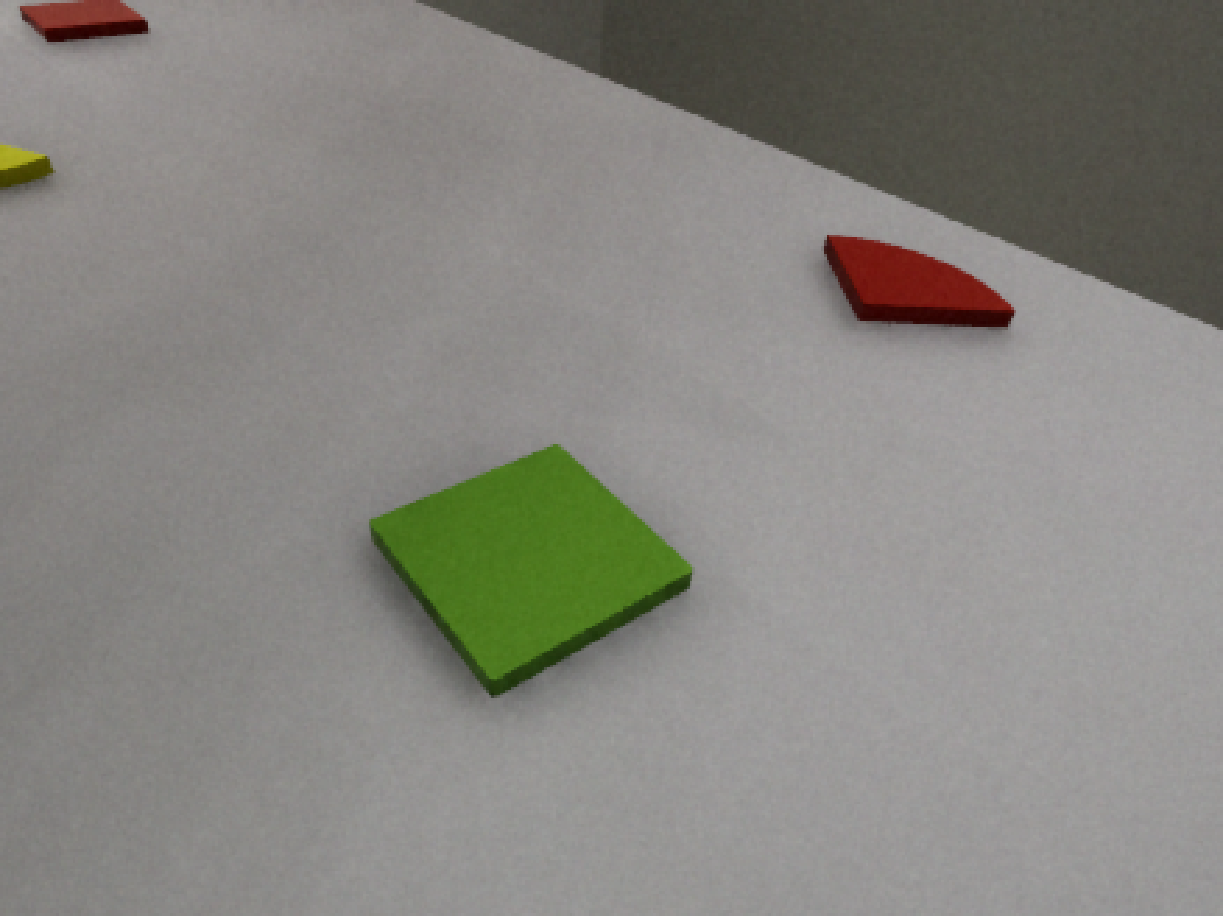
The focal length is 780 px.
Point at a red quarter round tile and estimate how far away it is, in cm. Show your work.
Position in the image: (880, 297)
Opposite edges: (835, 275), (1005, 299)
Size in the image = √((1005 − 835)² + (299 − 275)²) = 172 px
True size ≈ 2.7 cm
Distance from the camera = focal length × true size / size in the image = 780 × 2.7 / 172 = 12.2 cm
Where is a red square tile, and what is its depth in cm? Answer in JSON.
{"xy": [113, 18], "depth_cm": 20.3}
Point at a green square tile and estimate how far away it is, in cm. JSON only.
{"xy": [551, 596], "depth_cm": 7.6}
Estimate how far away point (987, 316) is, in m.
0.123
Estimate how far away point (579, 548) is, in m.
0.081
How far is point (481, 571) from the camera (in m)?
0.078
